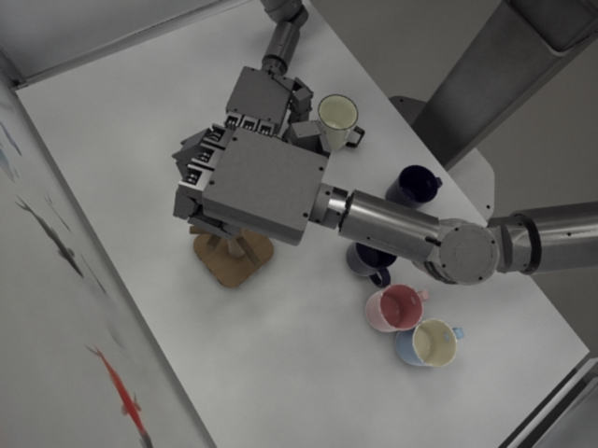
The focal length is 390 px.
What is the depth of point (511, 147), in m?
1.856
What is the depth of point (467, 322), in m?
0.790
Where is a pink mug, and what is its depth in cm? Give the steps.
Position in the image: (397, 312)
Edge pixels: (368, 301), (422, 314)
Span in the image = sqrt((422 - 368)^2 + (314 - 301)^2) = 56 px
True span: about 10.0 cm
Distance from the camera = focal length * true span / span in the image = 390 * 10.0 / 56 = 69.6 cm
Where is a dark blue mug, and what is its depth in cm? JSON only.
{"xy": [413, 192], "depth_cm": 85.4}
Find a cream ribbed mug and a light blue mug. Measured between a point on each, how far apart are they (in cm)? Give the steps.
Cream ribbed mug: pixel (330, 109), depth: about 83.9 cm
Light blue mug: pixel (427, 341), depth: about 76.1 cm
Gap in the image plane: about 50.5 cm
Depth gap = 83.9 - 76.1 = 7.8 cm
Distance = sqrt(gap in the image plane^2 + depth gap^2) = sqrt(50.5^2 + 7.8^2) = 51.1 cm
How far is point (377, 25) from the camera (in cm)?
197.8
